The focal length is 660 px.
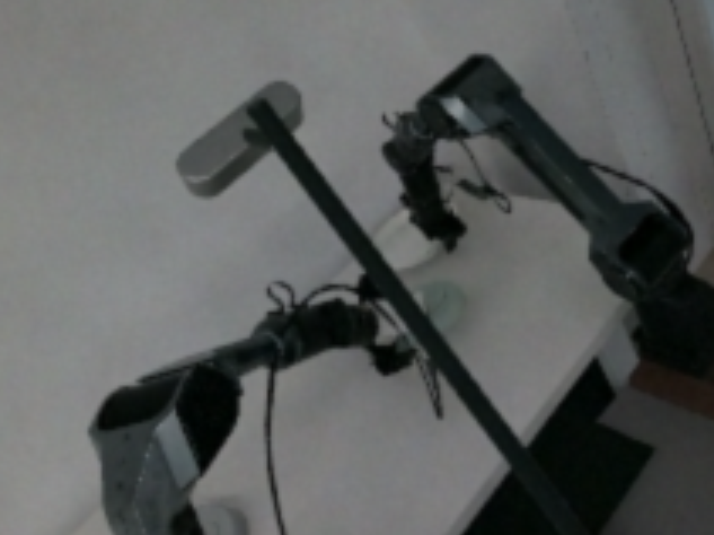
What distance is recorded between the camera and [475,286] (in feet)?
3.500

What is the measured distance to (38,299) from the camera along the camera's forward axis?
3.553 ft

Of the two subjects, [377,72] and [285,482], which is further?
[377,72]

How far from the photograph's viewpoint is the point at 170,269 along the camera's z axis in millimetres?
1169

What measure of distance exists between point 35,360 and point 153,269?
0.206 meters

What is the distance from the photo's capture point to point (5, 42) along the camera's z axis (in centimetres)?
100.2

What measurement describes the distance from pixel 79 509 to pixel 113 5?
77.8 centimetres

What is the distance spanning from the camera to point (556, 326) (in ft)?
2.940

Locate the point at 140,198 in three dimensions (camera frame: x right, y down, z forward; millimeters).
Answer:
(-315, -107, 1124)

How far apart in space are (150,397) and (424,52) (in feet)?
3.236

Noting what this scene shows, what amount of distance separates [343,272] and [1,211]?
1.794 ft

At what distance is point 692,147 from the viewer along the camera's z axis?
3.873 ft

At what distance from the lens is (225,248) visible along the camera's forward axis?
1.208 metres

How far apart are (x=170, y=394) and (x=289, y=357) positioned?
7.00 inches

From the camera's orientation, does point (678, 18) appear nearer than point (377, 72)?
Yes

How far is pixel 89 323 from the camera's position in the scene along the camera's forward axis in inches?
44.25

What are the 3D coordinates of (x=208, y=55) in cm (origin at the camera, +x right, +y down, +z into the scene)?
(-21.8, -33.6, 113.2)

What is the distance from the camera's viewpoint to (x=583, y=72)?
3.442 ft

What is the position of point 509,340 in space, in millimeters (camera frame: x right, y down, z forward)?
(227, 106, 930)

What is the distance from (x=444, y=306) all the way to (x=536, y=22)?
49.5 centimetres
